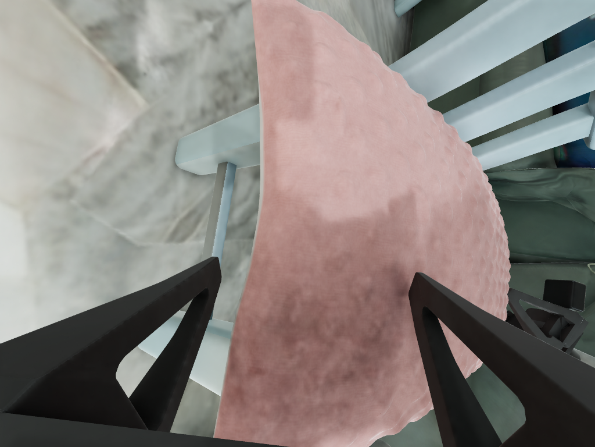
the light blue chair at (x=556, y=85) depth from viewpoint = 21.0 cm
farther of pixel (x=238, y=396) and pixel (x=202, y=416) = pixel (x=202, y=416)
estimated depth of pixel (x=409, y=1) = 105.7 cm
